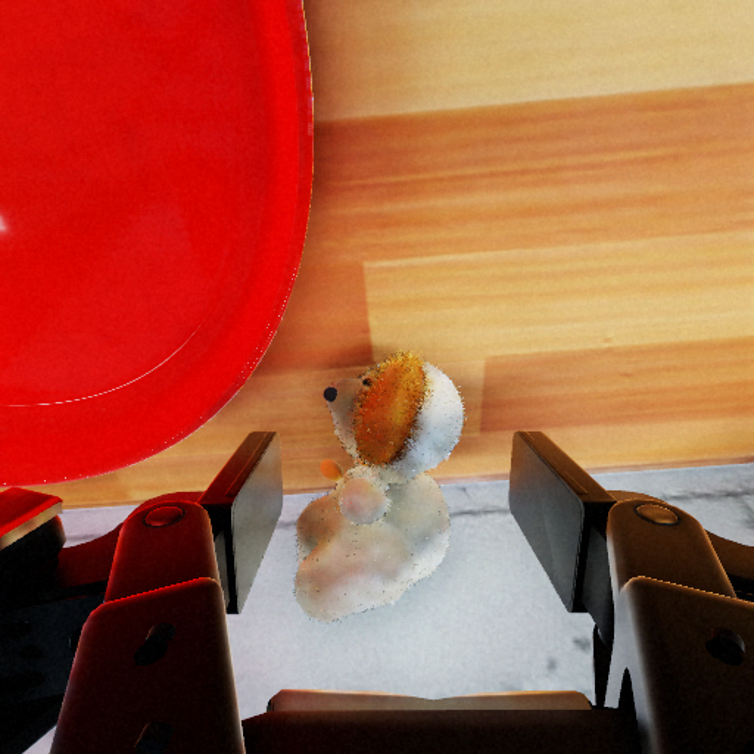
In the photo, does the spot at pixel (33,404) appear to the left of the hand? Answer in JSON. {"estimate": true}
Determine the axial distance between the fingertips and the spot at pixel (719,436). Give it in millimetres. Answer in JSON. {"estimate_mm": 27}
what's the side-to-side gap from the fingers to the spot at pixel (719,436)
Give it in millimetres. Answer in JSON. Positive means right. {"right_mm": 107}
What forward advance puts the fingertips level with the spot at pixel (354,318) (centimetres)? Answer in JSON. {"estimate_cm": 0.8}
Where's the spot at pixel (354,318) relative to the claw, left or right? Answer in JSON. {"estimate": "left"}
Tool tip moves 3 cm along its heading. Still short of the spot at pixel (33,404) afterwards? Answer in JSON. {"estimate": false}
